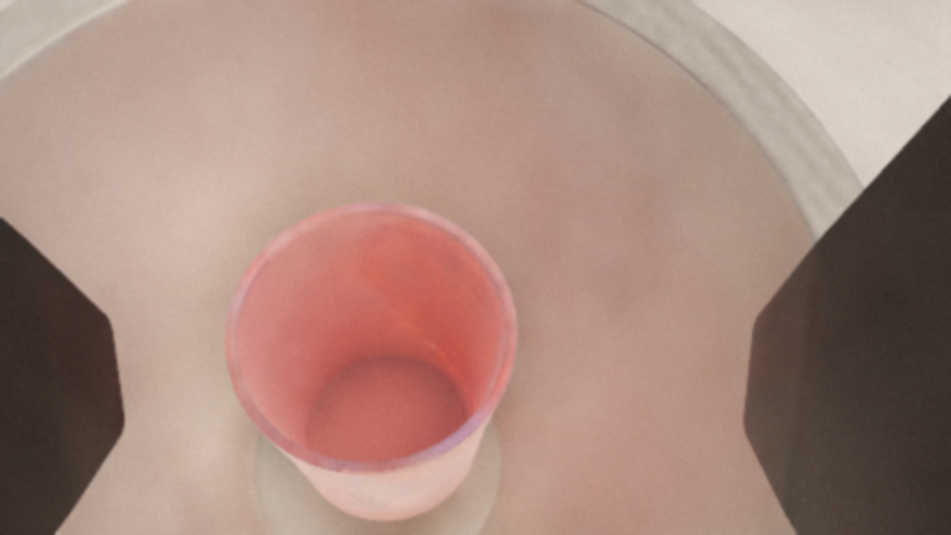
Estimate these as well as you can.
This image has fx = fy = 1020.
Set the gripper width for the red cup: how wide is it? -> Just about 4.3 cm.
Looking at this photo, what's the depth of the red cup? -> The depth is 18.6 cm.
